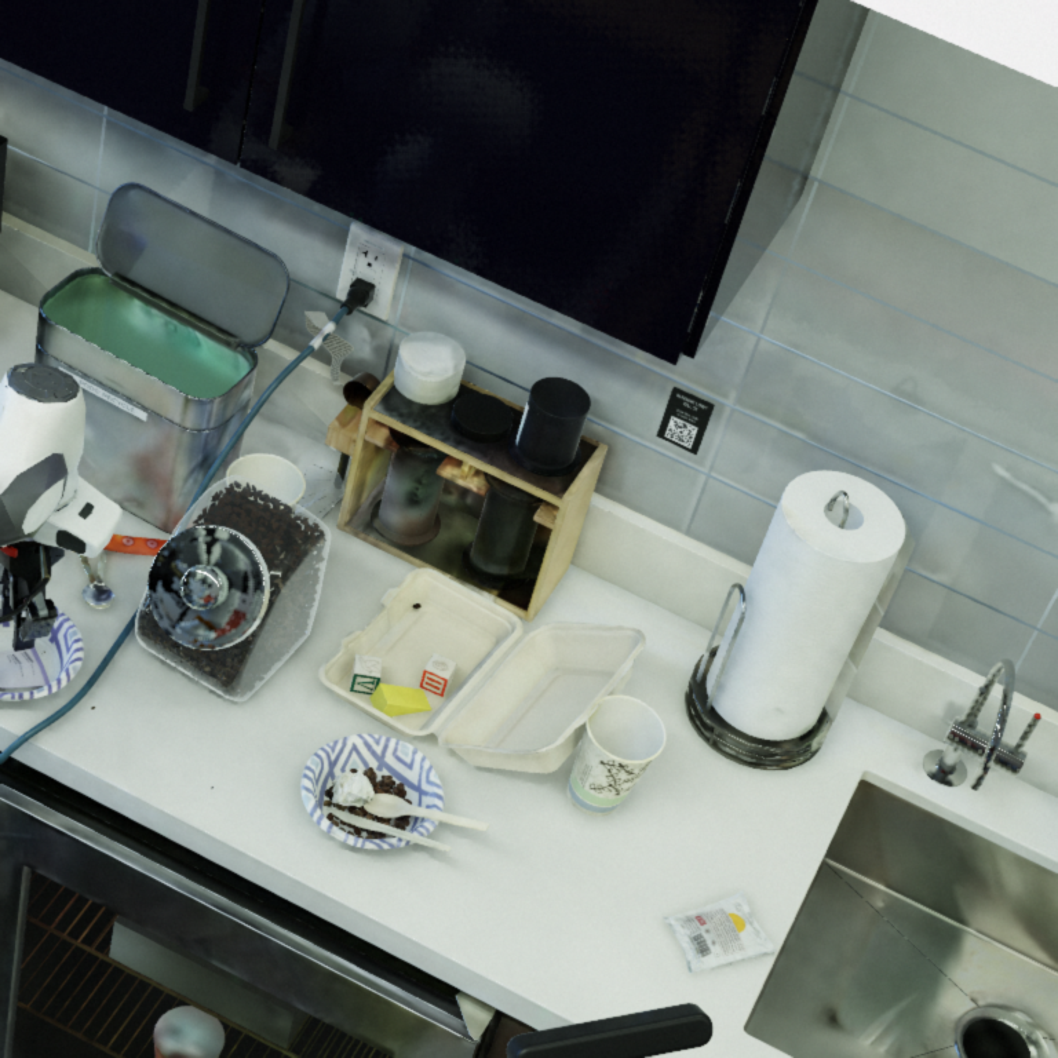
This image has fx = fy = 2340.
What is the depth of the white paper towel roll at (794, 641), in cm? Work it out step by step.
True size ≈ 31.9 cm
Edge pixels: (753, 736), (865, 481)
Size in pixels = sqrt((865 - 753)^2 + (736 - 481)^2) = 279 px
Distance from the camera = focal length * true size / size in pixels = 2340 * 31.9 / 279 = 267.5 cm
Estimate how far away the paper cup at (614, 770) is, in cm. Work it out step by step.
True size ≈ 13.5 cm
Edge pixels: (602, 816), (634, 698)
Size in pixels = sqrt((634 - 602)^2 + (816 - 698)^2) = 122 px
Distance from the camera = focal length * true size / size in pixels = 2340 * 13.5 / 122 = 258.9 cm
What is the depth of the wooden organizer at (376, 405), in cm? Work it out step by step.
True size ≈ 31.5 cm
Edge pixels: (329, 424), (578, 538)
Size in pixels = sqrt((578 - 329)^2 + (538 - 424)^2) = 274 px
Distance from the camera = focal length * true size / size in pixels = 2340 * 31.5 / 274 = 269.0 cm
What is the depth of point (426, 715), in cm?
258.0
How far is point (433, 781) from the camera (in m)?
2.47
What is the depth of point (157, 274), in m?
2.65
